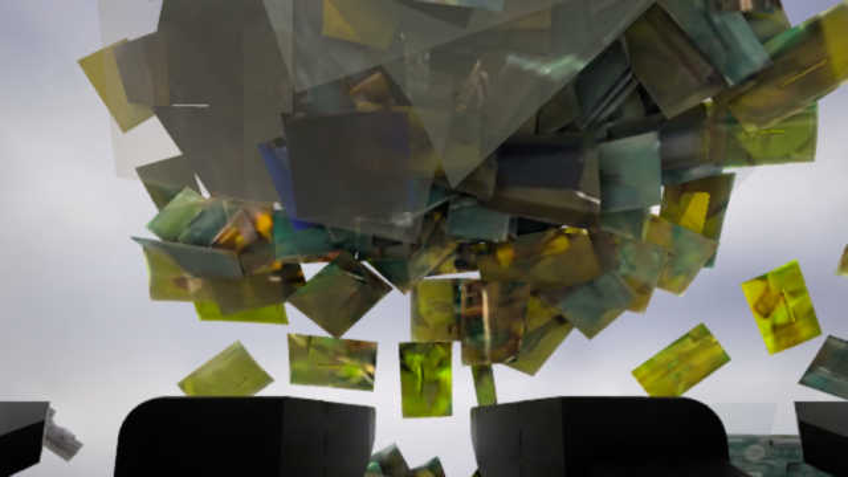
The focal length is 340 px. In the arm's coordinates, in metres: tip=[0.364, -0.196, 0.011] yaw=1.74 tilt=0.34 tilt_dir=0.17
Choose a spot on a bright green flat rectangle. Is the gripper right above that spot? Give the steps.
Bright green flat rectangle: at (429, 400)
Spot straight below the gripper: (423, 356)
Offset right in the image ≈ 0.004 m
Offset up in the image ≈ -0.025 m
Image right, in the arm's axes = (cos(yaw), sin(yaw)) = (cos(1.74), sin(1.74)) = (-0.168, 0.986)
Image up, in the arm's axes = (-sin(yaw), cos(yaw)) = (-0.986, -0.168)
Move = offset right × image right + offset up × image up = 0.004 × (-0.168, 0.986) + (-0.025) × (-0.986, -0.168) = (0.024, 0.008) m
Target = tip + move = (0.364, -0.196) + (0.024, 0.008) = (0.388, -0.188) m
Distance to move = √(0.024² + 0.008²) = 0.025 m
Lined up (within 0.02 m)? 0.025 ≥ 0.02, so no
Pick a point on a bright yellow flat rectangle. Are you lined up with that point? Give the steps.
Bright yellow flat rectangle: at (783, 310)
Spot straight below the gripper: (423, 356)
Offset right in the image ≈ 0.172 m
Offset up in the image ≈ 0.024 m
Image right, in the arm's axes = (cos(yaw), sin(yaw)) = (cos(1.74), sin(1.74)) = (-0.168, 0.986)
Image up, in the arm's axes = (-sin(yaw), cos(yaw)) = (-0.986, -0.168)
Move = offset right × image right + offset up × image up = 0.172 × (-0.168, 0.986) + 0.024 × (-0.986, -0.168) = (-0.053, 0.166) m
Target = tip + move = (0.364, -0.196) + (-0.053, 0.166) = (0.311, -0.030) m
Distance to move = √((-0.053)² + 0.166²) = 0.174 m
Lined up (within 0.02 m)? 0.174 ≥ 0.02, so no
